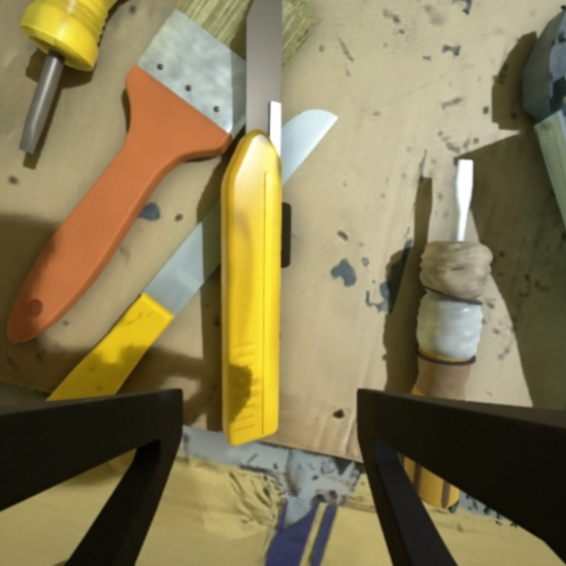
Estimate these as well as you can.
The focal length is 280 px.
**Question:** Is the gripper lined up with the tape wrapped flat screwdriver at (467, 267) to within 40mm? Write 1 for yes and 0 for no.
**Answer:** 0

**Question:** How big is the gap between the gripper tips and the yellow utility knife at (258, 290)?
**Answer:** 54mm

**Question:** How far is the yellow handled long knife at (140, 318) from the end effector fingertips?
**Answer:** 87mm

**Question:** In the left-right direction, how far is the orange handled paint brush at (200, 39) from the fingers?
**Answer:** Left by 35mm

**Question:** Estimate the left/right move needed to align the gripper with the spot at (124, 230).
**Answer:** Left by 74mm

**Question:** How far should the fingers shift up or down, in the wrist frame, to be in line with the orange handled paint brush?
**Answer:** Up by 146mm

**Question:** How far should the hand move laterally to line up with the spot at (382, 165)?
**Answer:** Right by 56mm

**Question:** In the approach direction, what's the distance between the fingertips and the orange handled paint brush?
**Answer:** 46mm

